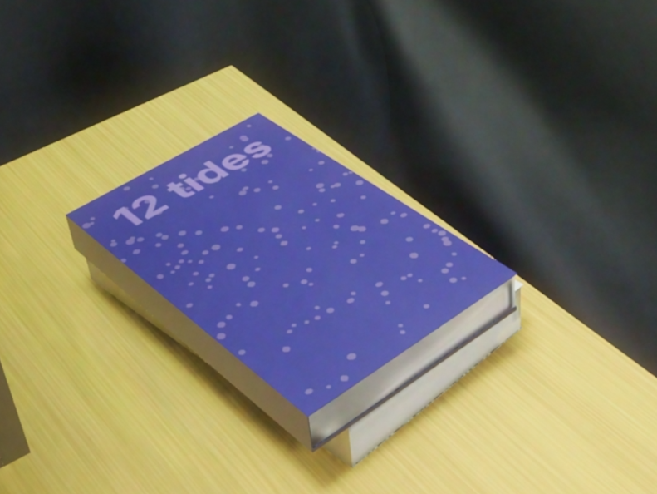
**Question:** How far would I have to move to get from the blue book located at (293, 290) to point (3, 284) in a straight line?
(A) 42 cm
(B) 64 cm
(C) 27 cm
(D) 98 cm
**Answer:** C

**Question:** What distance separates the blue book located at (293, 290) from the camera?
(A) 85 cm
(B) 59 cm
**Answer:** A

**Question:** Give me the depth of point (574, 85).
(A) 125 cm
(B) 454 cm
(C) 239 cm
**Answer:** A

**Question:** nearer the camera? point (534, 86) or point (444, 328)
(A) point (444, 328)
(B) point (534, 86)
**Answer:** A

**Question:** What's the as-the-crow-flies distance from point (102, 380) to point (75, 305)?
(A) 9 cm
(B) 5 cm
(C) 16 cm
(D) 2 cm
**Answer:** A

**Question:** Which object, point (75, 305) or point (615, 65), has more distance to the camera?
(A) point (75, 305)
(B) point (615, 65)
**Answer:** B

